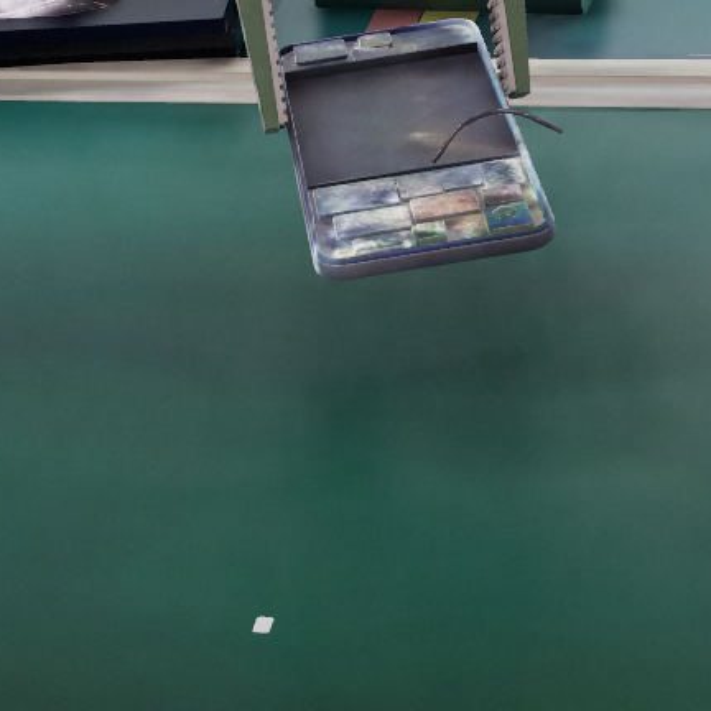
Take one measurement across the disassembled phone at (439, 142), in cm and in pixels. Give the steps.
Real size ≈ 8.5 cm
Opposite edges: (294, 166), (551, 125)
Size in pixels = √((551 − 294)² + (166 − 125)²) = 260 px
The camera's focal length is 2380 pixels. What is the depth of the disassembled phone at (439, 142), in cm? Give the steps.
Distance = focal length × real size / size in pixels = 2380 × 8.5 / 260 = 77.8 cm
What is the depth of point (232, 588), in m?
0.713
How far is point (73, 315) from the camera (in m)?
0.857
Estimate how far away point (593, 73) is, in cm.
96.5
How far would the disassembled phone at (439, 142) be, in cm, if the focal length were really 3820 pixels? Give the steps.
Distance = focal length × real size / size in pixels = 3820 × 8.5 / 260 = 124.9 cm
